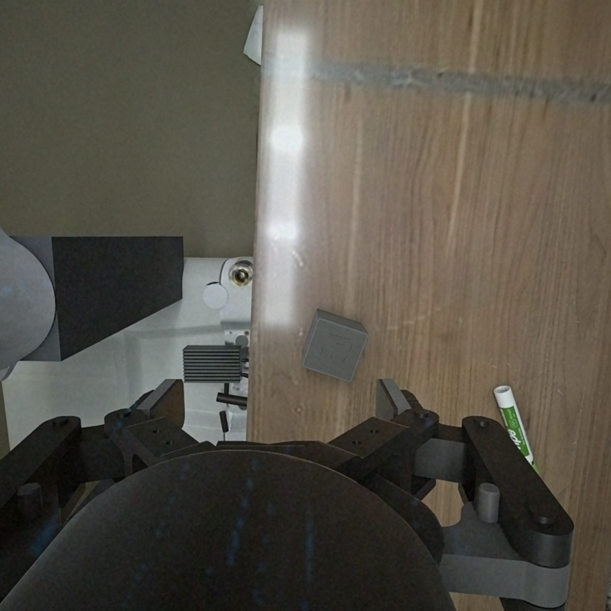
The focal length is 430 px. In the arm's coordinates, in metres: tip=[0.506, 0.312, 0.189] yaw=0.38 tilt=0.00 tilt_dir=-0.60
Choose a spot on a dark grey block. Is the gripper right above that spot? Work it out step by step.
Dark grey block: at (334, 346)
Where the gripper would land: (294, 301)
Error right in the picture ≈ 0.040 m
Error up in the picture ≈ -0.035 m
Picture right, in the arm's axes = (cos(yaw), sin(yaw)) = (cos(0.38), sin(0.38)) = (0.929, 0.371)
Picture up, in the arm's axes = (-sin(yaw), cos(yaw)) = (-0.371, 0.929)
Move = error right · picture right + error up · picture up = 0.040 · (0.929, 0.371) + (-0.035) · (-0.371, 0.929) = (0.050, -0.018) m
Target = tip + move = (0.506, 0.312) + (0.050, -0.018) = (0.556, 0.294) m
Distance to move = √(0.050² + (-0.018)²) = 0.053 m
Lined up (within 0.02 m)? 0.053 ≥ 0.02, so no
